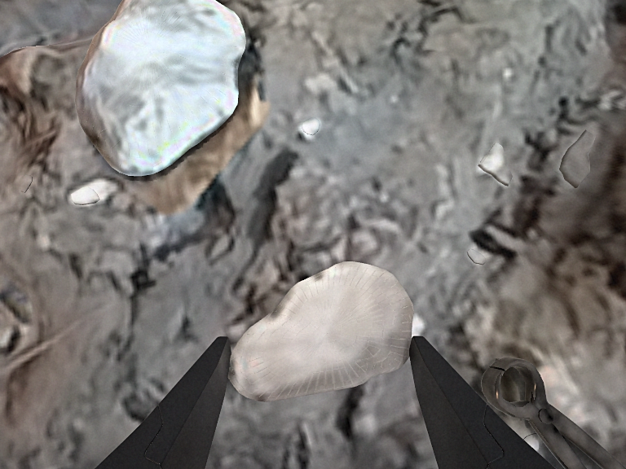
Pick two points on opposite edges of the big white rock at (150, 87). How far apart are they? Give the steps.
Real span ≈ 10.3 cm
Endpoints: (76, 87), (237, 87)
Span in the image = 237 - 76 = 161 px
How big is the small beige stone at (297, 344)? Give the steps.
Real span ≈ 7.8 cm
Endpoints: (228, 374), (410, 298)
Span in the image = sqrt((410 - 228)^2 + (374 - 298)^2) = 197 px
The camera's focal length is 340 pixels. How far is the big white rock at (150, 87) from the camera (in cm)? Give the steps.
Depth = focal length * real span / span in the image = 340 * 10.3 / 161 = 21.8 cm
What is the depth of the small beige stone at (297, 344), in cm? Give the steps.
Depth = focal length * real span / span in the image = 340 * 7.8 / 197 = 13.5 cm
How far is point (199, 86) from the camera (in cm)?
21.4
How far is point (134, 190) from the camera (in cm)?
22.3
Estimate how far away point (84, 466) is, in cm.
19.4
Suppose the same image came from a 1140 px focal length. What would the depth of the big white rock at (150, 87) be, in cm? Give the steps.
Depth = focal length * real span / span in the image = 1140 * 10.3 / 161 = 72.9 cm
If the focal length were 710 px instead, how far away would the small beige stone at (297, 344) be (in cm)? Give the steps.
Depth = focal length * real span / span in the image = 710 * 7.8 / 197 = 28.1 cm
